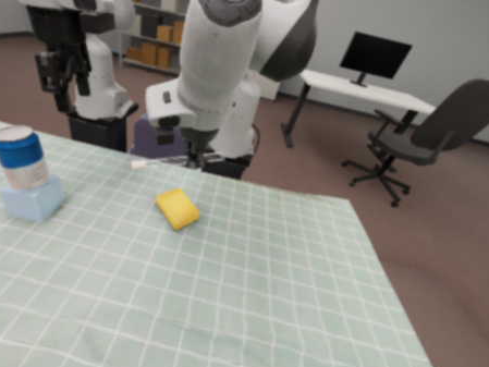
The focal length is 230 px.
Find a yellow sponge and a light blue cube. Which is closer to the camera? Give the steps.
Yellow sponge: pixel (178, 219), depth ≈ 49.4 cm
Light blue cube: pixel (38, 202), depth ≈ 43.5 cm
Compare the depths: 43.5 < 49.4
Closer to the camera: light blue cube
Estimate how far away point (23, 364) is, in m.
0.29
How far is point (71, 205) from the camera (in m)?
0.51
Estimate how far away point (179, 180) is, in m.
0.65
